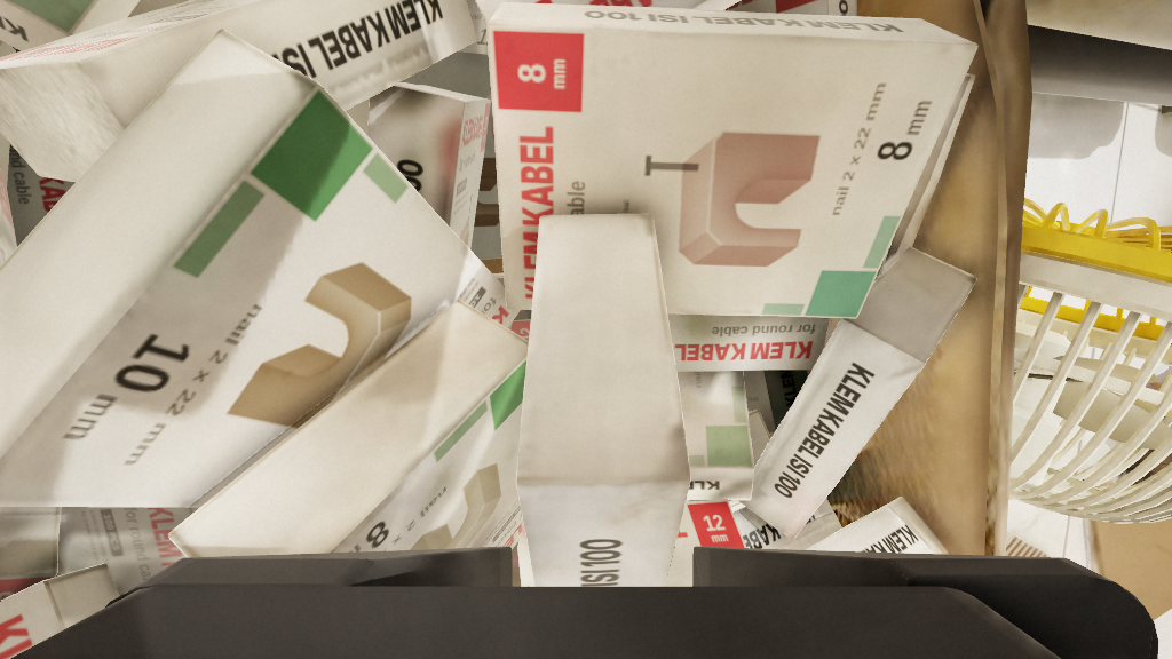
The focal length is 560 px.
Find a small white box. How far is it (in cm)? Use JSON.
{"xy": [616, 357], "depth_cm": 9.3}
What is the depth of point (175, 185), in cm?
7.4
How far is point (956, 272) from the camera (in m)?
0.186
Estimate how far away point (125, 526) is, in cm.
17.8
